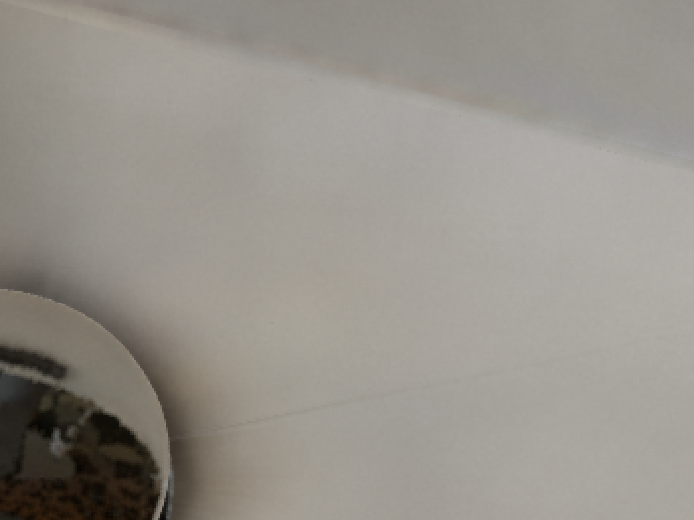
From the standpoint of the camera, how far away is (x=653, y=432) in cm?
64.5

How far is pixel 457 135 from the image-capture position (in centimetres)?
66.4

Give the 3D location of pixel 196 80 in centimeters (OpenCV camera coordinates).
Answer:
(-2.9, -3.5, 66.5)

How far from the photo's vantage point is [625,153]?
2.181 feet

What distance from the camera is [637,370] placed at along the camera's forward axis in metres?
0.650

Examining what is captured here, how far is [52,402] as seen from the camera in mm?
620

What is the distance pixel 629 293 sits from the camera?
65.5 centimetres

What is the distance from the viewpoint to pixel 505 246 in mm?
657

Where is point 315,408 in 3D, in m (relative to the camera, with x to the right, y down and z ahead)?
(-0.006, 0.028, 0.644)

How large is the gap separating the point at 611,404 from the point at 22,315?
11.4 cm

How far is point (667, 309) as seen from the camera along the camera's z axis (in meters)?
0.655

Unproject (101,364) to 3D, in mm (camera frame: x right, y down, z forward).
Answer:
(-45, 19, 627)

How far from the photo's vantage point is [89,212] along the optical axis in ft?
2.148
